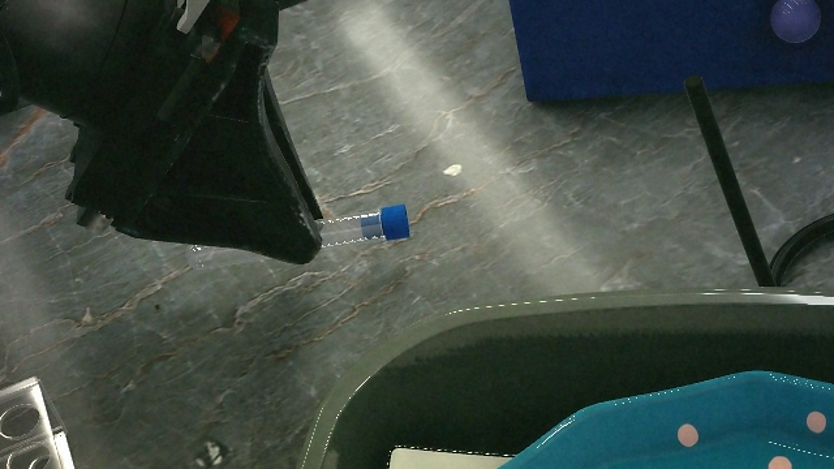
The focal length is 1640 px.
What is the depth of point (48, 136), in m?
0.737
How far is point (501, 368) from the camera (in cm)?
52.9
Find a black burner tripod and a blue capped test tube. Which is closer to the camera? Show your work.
Black burner tripod: at (697, 98), depth ~ 48.4 cm
Blue capped test tube: at (356, 235), depth ~ 61.7 cm
Compare the depths: 48.4 < 61.7
Closer to the camera: black burner tripod
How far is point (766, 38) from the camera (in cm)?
65.2
